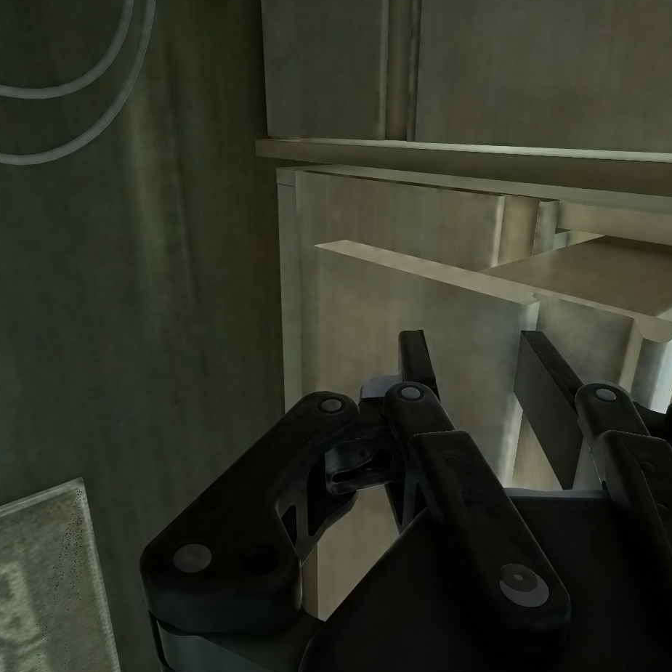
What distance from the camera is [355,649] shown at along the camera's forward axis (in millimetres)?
68

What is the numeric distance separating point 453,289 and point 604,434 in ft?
0.276

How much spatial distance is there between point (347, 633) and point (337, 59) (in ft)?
1.637

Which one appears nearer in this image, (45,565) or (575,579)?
(575,579)

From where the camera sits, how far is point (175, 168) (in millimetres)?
557

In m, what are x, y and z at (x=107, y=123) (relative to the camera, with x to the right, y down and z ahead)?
(-0.217, -0.202, 0.493)

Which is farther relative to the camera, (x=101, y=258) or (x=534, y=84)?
(x=101, y=258)

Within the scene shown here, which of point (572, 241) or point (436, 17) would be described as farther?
point (572, 241)

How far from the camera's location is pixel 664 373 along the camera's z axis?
136 mm

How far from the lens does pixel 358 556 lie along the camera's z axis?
0.867 ft

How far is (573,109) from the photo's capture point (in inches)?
12.88

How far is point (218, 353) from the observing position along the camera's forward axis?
666 mm

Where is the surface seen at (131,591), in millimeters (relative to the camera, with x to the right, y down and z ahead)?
(-267, 335, 690)

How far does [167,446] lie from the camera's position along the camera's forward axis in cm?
65.8

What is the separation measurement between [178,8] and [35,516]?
546 mm

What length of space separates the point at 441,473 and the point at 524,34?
352 mm

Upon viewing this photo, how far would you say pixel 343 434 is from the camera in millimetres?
112
